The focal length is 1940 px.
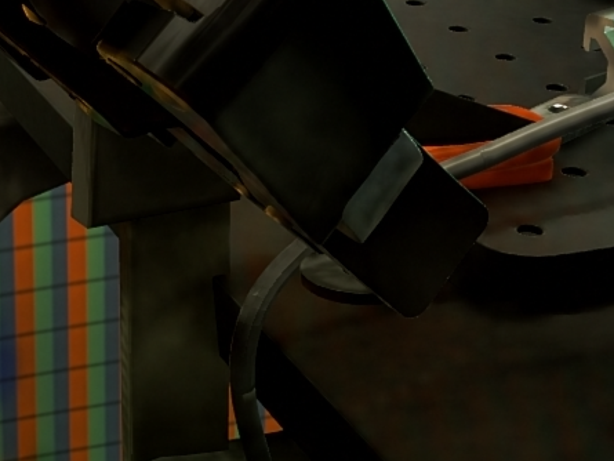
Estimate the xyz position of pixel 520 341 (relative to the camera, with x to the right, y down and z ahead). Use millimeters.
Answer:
(41, 21, 374)

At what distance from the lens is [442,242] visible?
0.308m

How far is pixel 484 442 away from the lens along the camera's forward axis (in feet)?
1.105

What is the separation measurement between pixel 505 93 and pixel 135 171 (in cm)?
12.9

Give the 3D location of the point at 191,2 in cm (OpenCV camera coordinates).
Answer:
(-1.3, -2.5, 21.6)

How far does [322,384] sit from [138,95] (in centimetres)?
10.6

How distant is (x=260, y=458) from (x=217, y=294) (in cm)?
4.2

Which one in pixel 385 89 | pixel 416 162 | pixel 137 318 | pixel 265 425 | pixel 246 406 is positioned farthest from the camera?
pixel 265 425

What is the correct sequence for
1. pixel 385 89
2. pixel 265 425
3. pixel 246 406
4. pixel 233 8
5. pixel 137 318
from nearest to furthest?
pixel 233 8 → pixel 385 89 → pixel 246 406 → pixel 137 318 → pixel 265 425

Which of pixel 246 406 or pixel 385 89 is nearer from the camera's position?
pixel 385 89

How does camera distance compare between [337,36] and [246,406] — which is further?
[246,406]

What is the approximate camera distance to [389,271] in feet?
0.996

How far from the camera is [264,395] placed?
38.3 cm

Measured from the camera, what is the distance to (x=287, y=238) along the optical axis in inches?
16.43

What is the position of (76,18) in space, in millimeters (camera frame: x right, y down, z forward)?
(-29, -26, 240)

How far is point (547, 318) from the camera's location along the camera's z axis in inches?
15.10

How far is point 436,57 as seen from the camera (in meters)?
0.494

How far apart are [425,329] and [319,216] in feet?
0.413

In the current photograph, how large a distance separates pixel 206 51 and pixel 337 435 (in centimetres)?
14.7

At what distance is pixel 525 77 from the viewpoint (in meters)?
0.481

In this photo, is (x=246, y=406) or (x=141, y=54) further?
(x=246, y=406)

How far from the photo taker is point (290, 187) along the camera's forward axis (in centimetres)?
24.3
